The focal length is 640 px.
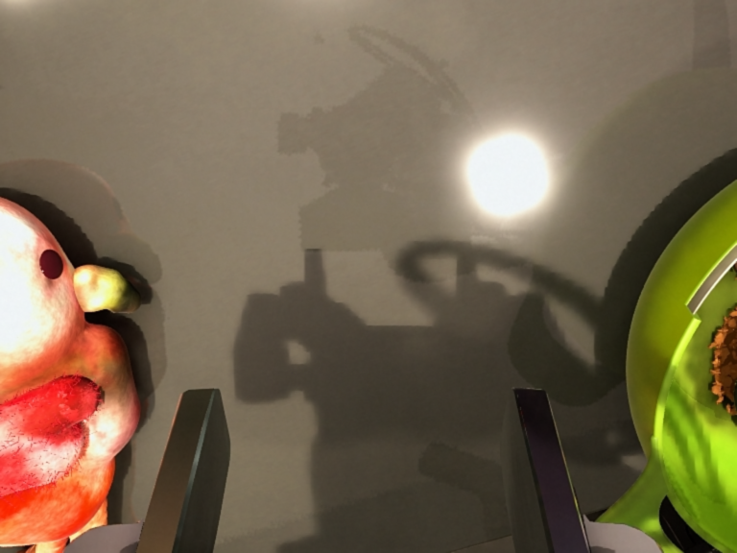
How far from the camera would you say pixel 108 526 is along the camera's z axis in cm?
10.3

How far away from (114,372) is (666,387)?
223mm

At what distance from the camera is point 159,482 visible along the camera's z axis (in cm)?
10.6

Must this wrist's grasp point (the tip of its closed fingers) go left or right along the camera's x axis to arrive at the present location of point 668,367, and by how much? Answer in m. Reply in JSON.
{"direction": "right", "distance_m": 0.104}

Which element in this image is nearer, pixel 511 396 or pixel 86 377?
pixel 511 396

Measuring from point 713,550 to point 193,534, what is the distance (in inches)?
22.08

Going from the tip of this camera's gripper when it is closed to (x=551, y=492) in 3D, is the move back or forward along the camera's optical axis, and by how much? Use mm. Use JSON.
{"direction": "back", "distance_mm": 29}

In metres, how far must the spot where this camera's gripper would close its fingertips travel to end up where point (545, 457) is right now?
0.039

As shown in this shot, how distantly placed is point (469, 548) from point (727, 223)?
1.531 m

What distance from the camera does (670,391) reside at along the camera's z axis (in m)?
0.306

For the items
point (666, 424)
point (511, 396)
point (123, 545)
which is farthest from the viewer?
point (666, 424)

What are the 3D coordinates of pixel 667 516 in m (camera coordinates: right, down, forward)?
(0.594, 0.478, 1.281)

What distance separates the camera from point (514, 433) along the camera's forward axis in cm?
11.9

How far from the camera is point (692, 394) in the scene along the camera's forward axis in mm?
313

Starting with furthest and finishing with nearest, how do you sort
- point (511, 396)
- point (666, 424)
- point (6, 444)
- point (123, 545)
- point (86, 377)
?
point (666, 424)
point (86, 377)
point (6, 444)
point (511, 396)
point (123, 545)

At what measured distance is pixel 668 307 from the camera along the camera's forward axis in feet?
0.754

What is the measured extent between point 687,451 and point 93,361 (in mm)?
272

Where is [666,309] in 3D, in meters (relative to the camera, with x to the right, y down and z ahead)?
(0.107, 0.012, 0.231)

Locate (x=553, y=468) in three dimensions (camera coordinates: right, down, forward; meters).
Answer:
(0.031, 0.032, 0.108)

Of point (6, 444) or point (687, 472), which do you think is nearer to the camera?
point (6, 444)

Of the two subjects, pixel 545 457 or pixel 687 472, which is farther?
pixel 687 472

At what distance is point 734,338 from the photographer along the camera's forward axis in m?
0.312

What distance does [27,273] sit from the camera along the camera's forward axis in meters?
0.248

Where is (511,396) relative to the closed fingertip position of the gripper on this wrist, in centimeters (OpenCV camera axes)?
(2.8, -0.3, -1.0)

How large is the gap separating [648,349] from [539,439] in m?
0.145

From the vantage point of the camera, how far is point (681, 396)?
31.0 centimetres
